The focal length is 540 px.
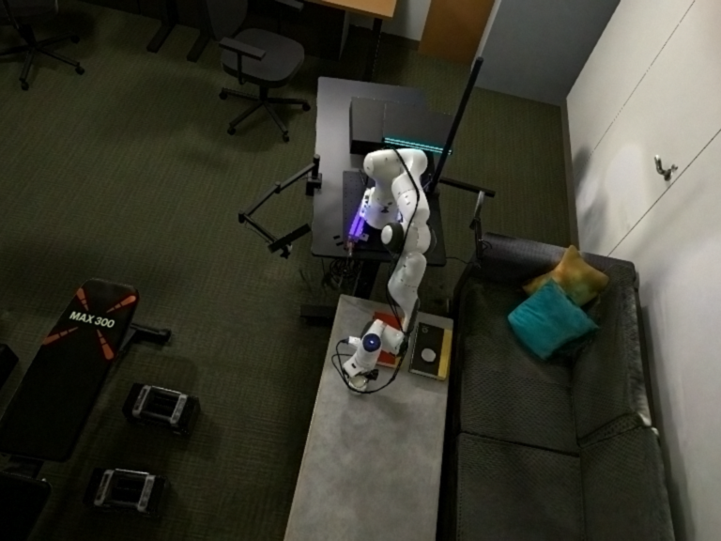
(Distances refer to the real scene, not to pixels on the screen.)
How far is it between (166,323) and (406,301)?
4.834 ft

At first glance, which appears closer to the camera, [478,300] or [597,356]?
[597,356]

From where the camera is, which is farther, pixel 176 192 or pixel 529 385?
pixel 176 192

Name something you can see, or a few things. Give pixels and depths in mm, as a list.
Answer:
- black book [438,370]: 2379 mm
- teal pillow [554,326]: 2469 mm

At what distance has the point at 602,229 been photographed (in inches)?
125.94

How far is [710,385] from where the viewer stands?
2.022 metres

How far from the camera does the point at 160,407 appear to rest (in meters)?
2.497

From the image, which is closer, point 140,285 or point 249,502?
point 249,502

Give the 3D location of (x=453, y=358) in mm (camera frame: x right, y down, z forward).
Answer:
(513, 482, 2980)

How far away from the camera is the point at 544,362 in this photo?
8.358 ft

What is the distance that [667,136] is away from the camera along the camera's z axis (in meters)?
2.715

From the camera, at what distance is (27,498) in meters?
1.950

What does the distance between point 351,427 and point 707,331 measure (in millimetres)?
1450

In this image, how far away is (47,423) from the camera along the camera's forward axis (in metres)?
2.104

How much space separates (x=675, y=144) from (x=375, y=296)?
67.28 inches

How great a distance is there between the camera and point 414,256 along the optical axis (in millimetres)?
1934

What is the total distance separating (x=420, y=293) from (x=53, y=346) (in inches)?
74.10

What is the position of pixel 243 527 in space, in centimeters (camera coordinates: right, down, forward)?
(-50.8, 111.6, 236.2)
